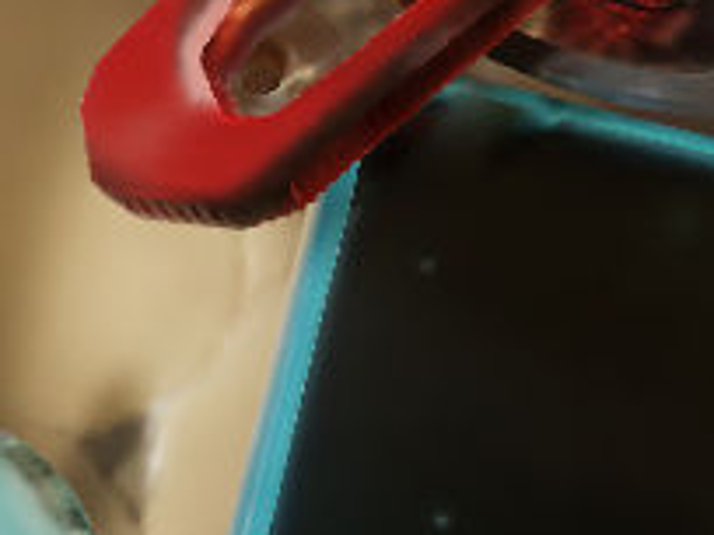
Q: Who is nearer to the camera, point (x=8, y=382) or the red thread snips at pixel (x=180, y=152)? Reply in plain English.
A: Should be the red thread snips at pixel (x=180, y=152).
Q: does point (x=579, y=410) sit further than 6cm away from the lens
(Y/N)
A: Y
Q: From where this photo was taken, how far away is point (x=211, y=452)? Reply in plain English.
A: It's about 14.0cm away.
